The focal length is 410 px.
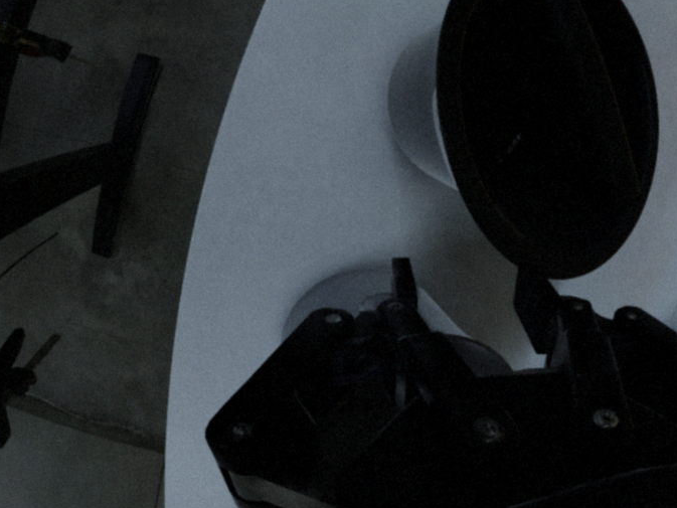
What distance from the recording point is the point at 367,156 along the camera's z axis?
30.9 centimetres

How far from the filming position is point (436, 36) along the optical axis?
193 millimetres

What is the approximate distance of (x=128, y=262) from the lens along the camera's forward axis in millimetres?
1156

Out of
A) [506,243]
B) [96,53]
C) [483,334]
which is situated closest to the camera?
[506,243]

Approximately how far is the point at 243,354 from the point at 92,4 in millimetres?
1158

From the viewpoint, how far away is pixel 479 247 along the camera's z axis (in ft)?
1.145

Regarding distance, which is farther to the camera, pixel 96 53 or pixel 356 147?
pixel 96 53

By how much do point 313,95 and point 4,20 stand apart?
1.188 ft

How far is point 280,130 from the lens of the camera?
0.294 metres

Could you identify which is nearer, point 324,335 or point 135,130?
point 324,335

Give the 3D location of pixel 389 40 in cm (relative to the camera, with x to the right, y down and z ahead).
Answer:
(3.5, -16.2, 28.1)

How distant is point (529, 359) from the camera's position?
0.404 m

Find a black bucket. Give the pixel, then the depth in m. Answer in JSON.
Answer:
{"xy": [553, 160], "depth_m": 0.268}

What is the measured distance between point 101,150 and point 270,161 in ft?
2.592

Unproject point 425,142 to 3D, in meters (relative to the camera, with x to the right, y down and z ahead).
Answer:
(0.047, -0.063, 0.220)

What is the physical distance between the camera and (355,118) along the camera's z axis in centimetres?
29.8

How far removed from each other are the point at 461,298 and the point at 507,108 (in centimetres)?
17.5

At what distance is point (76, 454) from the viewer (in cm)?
110.5
